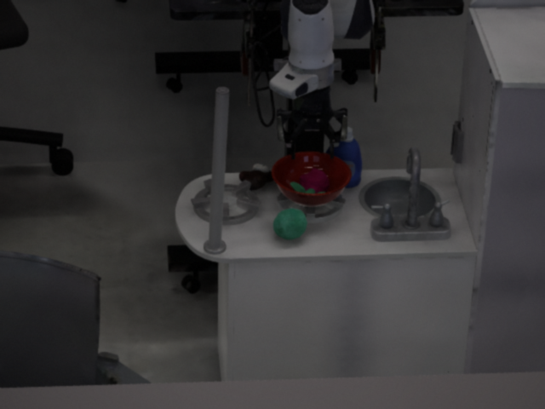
I want to know how far the spot at pixel (465, 402) is from the camera. A rough figure will do. Spell it out.
Two hundred thirty centimetres
camera to the green ball seen at (293, 222) distance pls
A rough figure will do. Spell it out.
Three hundred sixty-three centimetres
distance the green ball seen at (293, 222) and the toy tap knob seen at (387, 213)
A rough figure will do. Spell it out.
Nineteen centimetres
The toy tap knob seen at (387, 213) is less than 600 centimetres from camera, true? Write 1 for yes and 0 for no.
1
camera to the toy tap spout seen at (411, 157) distance pls
A rough figure will do. Spell it out.
Three hundred sixty-four centimetres
What's the distance to the spot at pixel (302, 82) from the camera position? A rough figure will do. Spell it out.
Three hundred fifty-nine centimetres
Give me the range from the camera to the spot at pixel (308, 381). A rough figure will do. Spell it out.
Two hundred thirty-three centimetres
